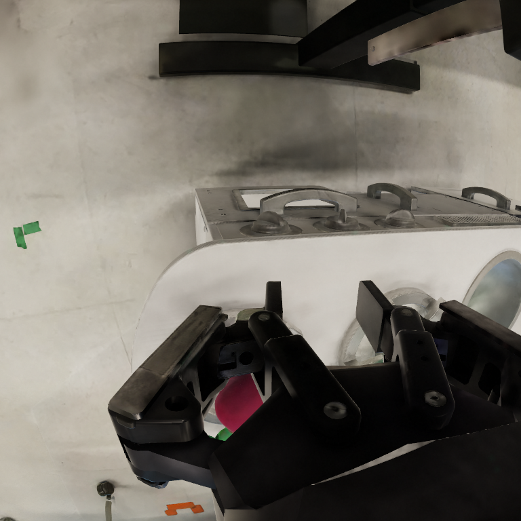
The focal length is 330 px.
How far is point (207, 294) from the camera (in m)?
0.27
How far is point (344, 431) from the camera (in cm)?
6.4
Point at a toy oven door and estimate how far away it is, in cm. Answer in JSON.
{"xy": [209, 199], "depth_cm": 48.7}
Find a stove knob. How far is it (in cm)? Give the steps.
Position in the image: (273, 220)
Edge pixels: (253, 222), (288, 222)
Size in the image = 288 - 253 = 35 px
True size ~ 3.3 cm
Distance = focal length * true size / size in the image = 330 * 3.3 / 35 = 31.1 cm
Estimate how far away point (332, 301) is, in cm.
30.3
